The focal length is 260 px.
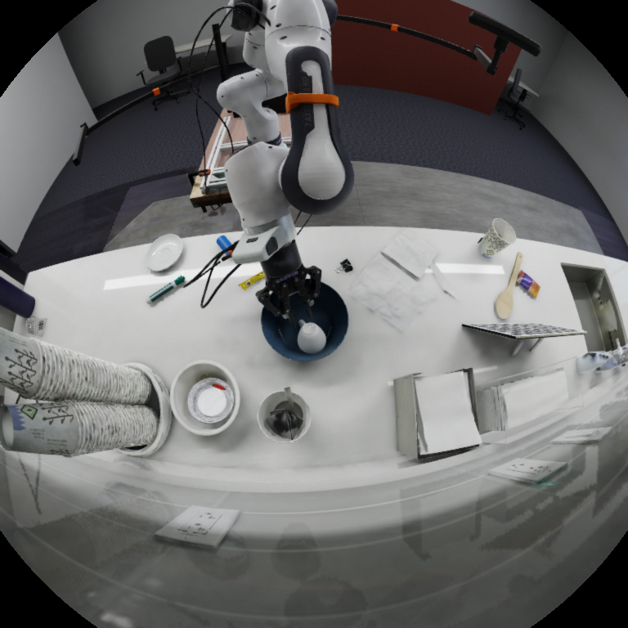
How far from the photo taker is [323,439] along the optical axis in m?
0.50

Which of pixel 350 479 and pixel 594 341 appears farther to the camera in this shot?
pixel 594 341

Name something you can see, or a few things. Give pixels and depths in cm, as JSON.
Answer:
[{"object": "wooden utensil", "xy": [507, 308], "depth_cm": 61.6}, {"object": "folded paper towels", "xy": [536, 397], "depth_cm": 40.5}, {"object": "napkins", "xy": [436, 422], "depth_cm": 42.1}, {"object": "dark blue water bottle", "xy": [17, 297], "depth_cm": 48.6}]

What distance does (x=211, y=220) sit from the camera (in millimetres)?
1742

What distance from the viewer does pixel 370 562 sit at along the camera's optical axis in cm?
14.8

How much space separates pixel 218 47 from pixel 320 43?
3.658ft

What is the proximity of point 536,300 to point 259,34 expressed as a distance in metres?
1.07

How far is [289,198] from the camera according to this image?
12.78 inches

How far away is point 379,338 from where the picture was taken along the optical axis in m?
0.58

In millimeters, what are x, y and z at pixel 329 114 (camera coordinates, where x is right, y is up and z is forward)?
(21, 257, 270)

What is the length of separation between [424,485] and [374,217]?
5.799ft

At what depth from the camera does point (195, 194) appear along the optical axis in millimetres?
879

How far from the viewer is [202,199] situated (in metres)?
0.89

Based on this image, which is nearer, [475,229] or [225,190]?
[225,190]

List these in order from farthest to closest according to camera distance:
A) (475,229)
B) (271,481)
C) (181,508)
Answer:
(475,229) > (271,481) > (181,508)

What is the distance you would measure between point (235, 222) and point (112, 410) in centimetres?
162.6

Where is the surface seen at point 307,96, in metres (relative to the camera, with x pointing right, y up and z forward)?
(-0.009, 0.274, 0.251)

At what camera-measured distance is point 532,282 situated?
638 millimetres
